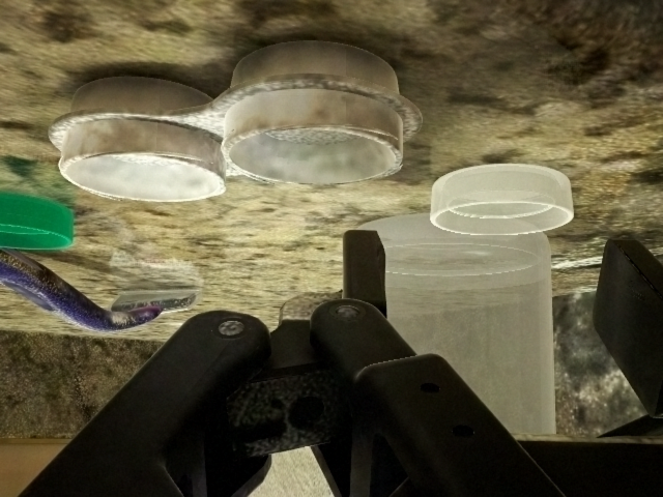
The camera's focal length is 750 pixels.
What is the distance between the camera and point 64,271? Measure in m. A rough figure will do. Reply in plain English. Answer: 0.30m or so.
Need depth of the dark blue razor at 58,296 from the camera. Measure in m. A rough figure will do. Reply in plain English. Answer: It's roughly 0.26m from the lens.
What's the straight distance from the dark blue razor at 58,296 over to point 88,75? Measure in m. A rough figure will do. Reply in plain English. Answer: Looks like 0.16m.
